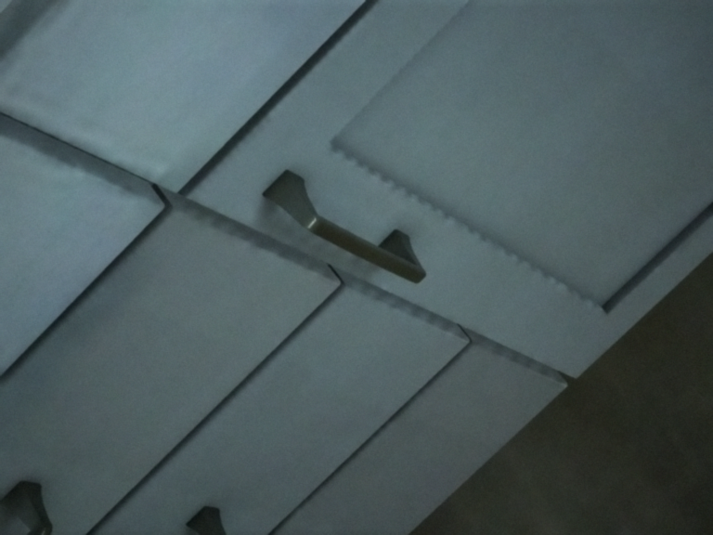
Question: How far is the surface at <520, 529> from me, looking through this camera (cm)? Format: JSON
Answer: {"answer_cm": 144.9}

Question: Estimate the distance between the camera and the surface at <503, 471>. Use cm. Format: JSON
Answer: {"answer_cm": 146.7}

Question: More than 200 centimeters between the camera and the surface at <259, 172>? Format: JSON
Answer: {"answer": false}

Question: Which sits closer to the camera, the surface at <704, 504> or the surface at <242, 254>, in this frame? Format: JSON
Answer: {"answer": "surface at <242, 254>"}

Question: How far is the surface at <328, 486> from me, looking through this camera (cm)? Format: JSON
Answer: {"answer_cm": 119.3}

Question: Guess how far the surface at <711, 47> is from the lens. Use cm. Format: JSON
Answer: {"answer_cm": 106.3}

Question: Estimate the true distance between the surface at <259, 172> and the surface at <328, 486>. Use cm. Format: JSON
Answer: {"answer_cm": 40.2}

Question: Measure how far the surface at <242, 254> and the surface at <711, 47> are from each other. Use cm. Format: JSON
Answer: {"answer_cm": 35.4}

